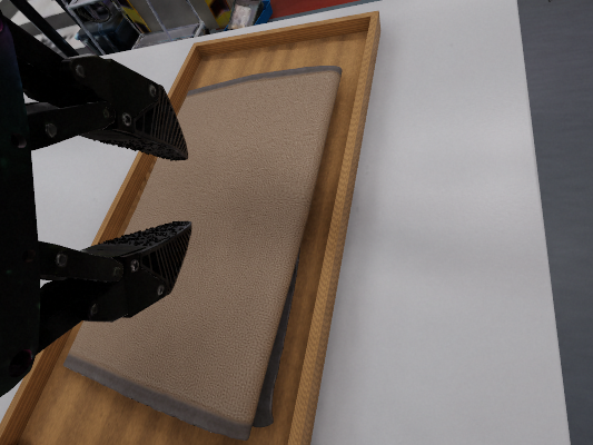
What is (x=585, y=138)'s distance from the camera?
1038 millimetres

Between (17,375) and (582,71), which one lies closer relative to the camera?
(17,375)

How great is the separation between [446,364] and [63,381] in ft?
1.066

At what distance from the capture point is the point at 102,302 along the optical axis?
112mm

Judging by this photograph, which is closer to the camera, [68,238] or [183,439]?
[183,439]

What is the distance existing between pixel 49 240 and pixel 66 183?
0.090 m

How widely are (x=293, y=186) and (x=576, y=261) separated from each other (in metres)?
1.008

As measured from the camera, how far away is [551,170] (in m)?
1.026

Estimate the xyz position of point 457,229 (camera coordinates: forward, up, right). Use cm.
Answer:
(25.0, -0.6, 12.7)

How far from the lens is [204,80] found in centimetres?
43.9

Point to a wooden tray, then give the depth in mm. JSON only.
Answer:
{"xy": [307, 388], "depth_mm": 210}

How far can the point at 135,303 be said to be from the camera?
13.1cm

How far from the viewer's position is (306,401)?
0.207 meters

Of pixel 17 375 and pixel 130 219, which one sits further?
pixel 130 219

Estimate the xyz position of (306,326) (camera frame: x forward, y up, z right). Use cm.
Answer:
(24.6, -8.0, 0.8)

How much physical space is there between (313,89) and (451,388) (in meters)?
0.278

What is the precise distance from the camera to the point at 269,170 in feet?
0.964

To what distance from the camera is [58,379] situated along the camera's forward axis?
295 mm
